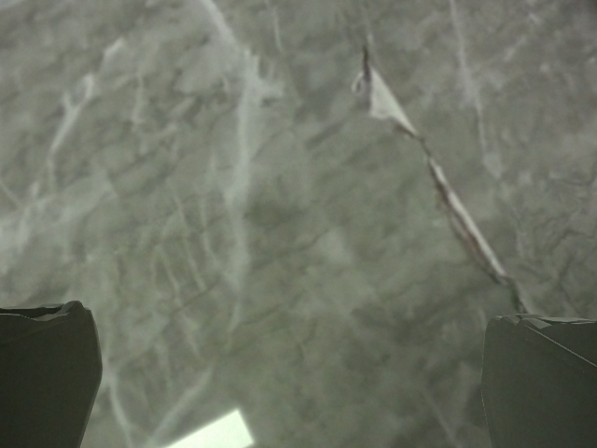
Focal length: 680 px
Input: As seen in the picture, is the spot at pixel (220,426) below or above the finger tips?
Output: below
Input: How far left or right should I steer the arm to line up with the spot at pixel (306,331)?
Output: 4mm right
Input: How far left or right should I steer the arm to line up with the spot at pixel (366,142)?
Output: 22mm right
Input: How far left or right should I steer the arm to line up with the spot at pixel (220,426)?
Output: 18mm left
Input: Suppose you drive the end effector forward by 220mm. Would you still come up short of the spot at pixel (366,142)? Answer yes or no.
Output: no
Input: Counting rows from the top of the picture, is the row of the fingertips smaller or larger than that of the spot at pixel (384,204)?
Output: larger
